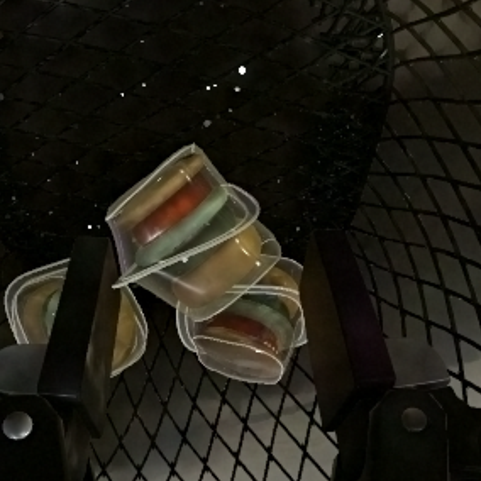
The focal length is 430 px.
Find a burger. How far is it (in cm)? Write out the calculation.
Position in the image: (199, 226)
Opposite edges: (127, 191), (242, 296)
Size in pixels = sqrt((242 - 127)^2 + (296 - 191)^2) = 156 px
Physical size ≈ 3.1 cm
Distance = focal length * physical size / size in pixels = 430 * 3.1 / 156 = 8.5 cm
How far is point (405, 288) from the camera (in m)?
0.146
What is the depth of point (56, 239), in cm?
12.8
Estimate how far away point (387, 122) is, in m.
0.098
